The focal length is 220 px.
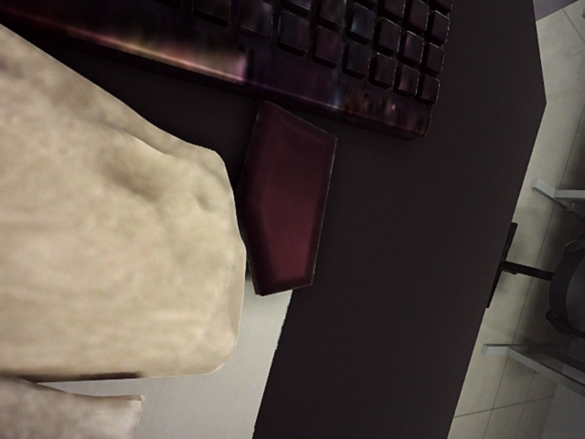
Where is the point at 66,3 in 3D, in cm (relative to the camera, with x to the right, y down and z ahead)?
(-8.2, -7.9, 8.1)

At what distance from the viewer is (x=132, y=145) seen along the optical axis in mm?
65

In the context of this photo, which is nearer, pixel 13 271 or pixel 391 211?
pixel 13 271

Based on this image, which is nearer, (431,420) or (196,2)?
(196,2)

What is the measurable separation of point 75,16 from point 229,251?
10.5cm

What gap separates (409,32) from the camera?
0.435 feet

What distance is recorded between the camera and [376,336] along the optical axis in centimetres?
18.8

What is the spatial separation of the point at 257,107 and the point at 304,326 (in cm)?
14.8

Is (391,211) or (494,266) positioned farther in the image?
(494,266)

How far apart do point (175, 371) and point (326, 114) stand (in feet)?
0.46

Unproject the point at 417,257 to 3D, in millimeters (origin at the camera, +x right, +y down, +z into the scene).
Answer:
(109, 33, 194)

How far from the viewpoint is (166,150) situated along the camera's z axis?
0.08 meters

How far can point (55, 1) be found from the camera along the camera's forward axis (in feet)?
0.26

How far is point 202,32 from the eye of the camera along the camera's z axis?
98mm

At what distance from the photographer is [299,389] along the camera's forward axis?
0.539 feet

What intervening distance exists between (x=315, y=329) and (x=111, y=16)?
0.20 m

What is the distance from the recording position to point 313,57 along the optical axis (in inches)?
4.57
